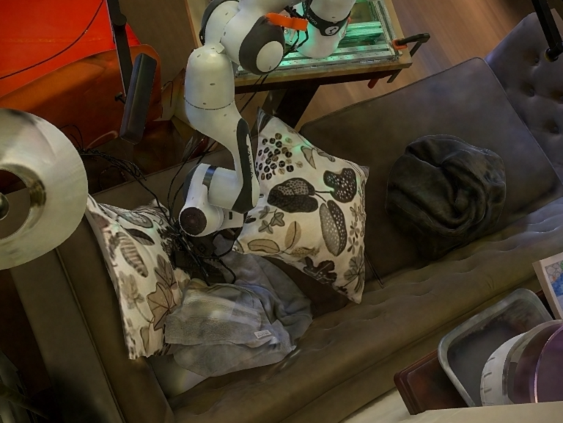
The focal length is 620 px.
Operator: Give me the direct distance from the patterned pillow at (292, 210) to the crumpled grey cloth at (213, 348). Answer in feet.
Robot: 1.3 feet
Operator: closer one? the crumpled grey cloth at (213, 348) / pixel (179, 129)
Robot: the crumpled grey cloth at (213, 348)
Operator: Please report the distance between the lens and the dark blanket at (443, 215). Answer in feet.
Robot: 6.1 feet
